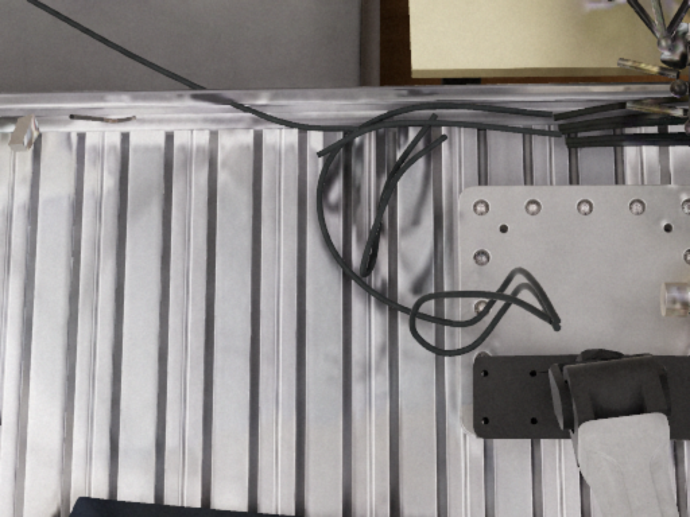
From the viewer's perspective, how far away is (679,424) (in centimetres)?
132.1

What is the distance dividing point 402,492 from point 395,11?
3.480ft

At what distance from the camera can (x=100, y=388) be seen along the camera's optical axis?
1.390m

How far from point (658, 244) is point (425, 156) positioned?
0.715ft

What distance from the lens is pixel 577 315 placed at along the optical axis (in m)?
1.370

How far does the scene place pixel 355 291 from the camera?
1.400 metres

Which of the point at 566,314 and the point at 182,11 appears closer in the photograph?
the point at 566,314

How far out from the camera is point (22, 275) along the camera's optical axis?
1.419 m

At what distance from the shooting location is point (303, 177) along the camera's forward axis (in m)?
1.440

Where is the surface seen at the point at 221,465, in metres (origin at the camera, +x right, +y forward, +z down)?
(-0.105, 1.369, 0.176)

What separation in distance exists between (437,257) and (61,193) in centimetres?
34.1

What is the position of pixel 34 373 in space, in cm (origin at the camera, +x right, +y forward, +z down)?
(-27.0, 139.7, 10.0)

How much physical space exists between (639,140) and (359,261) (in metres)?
0.269

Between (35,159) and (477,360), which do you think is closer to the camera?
(477,360)

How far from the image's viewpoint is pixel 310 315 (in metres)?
1.397

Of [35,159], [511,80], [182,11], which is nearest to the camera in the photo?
[35,159]

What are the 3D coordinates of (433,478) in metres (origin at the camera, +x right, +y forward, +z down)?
(0.075, 1.357, 0.186)

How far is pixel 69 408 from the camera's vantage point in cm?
140.0

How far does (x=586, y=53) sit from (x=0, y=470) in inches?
25.36

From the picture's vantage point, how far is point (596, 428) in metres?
1.174

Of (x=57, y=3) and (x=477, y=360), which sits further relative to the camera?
(x=57, y=3)

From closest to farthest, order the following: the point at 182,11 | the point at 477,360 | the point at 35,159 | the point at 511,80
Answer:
1. the point at 477,360
2. the point at 35,159
3. the point at 182,11
4. the point at 511,80

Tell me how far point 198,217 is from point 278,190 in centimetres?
7.4
